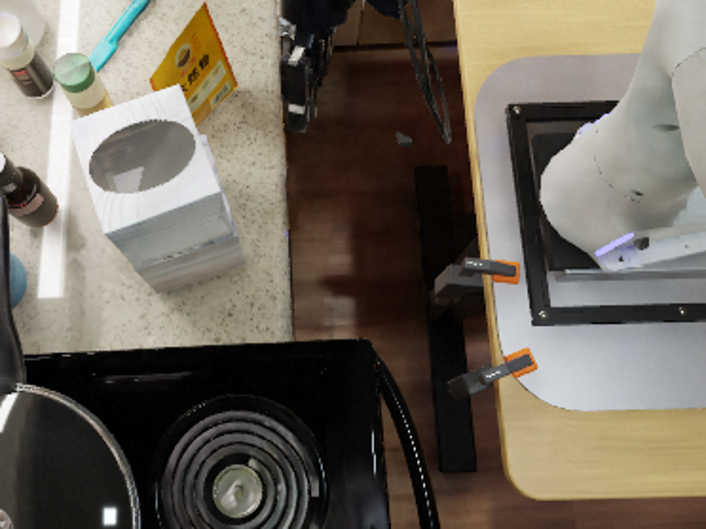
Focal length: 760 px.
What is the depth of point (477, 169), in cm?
100.1
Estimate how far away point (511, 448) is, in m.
0.886
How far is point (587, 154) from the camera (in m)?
0.805
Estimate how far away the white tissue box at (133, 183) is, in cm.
64.8
